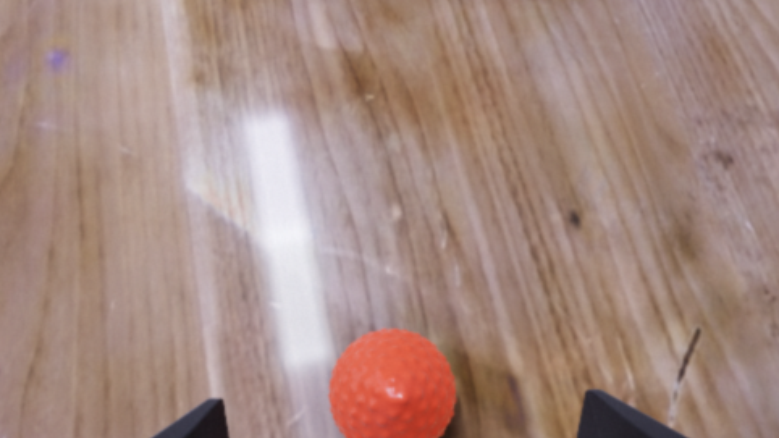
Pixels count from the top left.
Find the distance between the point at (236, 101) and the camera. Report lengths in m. Approx. 0.222 m
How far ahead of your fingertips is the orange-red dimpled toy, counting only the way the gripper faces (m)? Approx. 0.025 m
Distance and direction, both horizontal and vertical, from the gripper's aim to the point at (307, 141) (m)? 0.034 m to the left; 0.028 m up
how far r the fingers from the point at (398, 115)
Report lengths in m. Approx. 0.141 m
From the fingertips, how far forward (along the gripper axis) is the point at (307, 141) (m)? Approx. 0.128 m
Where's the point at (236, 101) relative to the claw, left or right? Left
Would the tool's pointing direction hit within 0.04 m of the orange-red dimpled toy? Yep
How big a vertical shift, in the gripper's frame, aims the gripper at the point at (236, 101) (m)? 0.042 m up
